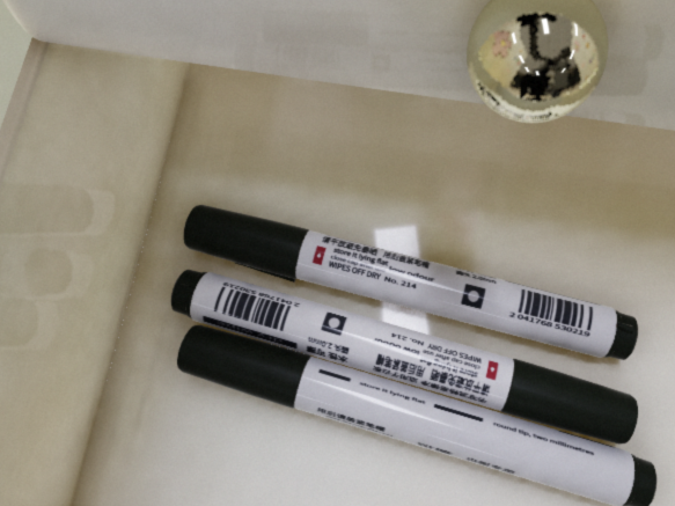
longest extent of the black capped marker at pixel column 445, row 358:
10 cm
camera range to the black capped marker at pixel column 445, row 358:
17 cm
